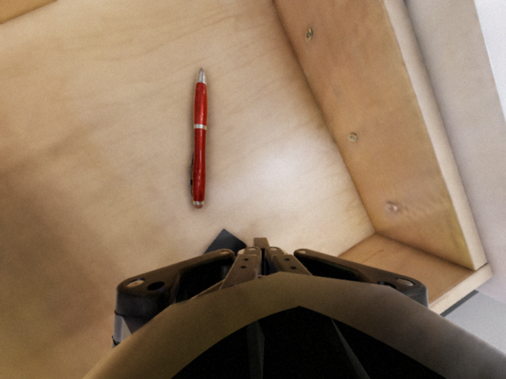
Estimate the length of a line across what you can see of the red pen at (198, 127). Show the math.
Actual span: about 13.4 cm
Edges: (196, 208), (200, 67)
Span in pixels = sqrt((200 - 196)^2 + (208 - 67)^2) = 141 px
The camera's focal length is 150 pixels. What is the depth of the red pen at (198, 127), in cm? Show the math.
Depth = focal length * actual span / span in pixels = 150 * 13.4 / 141 = 14.3 cm
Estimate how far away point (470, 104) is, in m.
0.087
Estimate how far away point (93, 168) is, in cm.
14.6
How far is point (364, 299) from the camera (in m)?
0.016
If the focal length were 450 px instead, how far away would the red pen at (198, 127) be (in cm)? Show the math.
Depth = focal length * actual span / span in pixels = 450 * 13.4 / 141 = 42.8 cm
